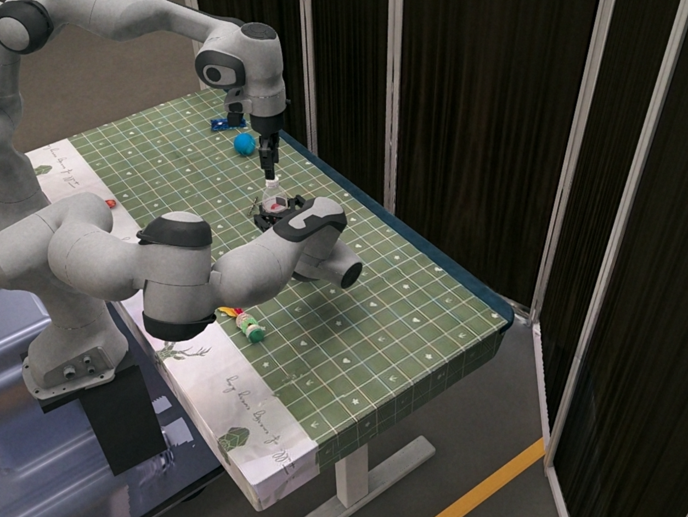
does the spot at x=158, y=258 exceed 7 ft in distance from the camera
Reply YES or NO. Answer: NO
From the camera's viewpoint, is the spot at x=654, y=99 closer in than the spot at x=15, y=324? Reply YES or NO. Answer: YES
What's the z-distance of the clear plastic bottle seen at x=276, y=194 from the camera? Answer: 5.6 ft
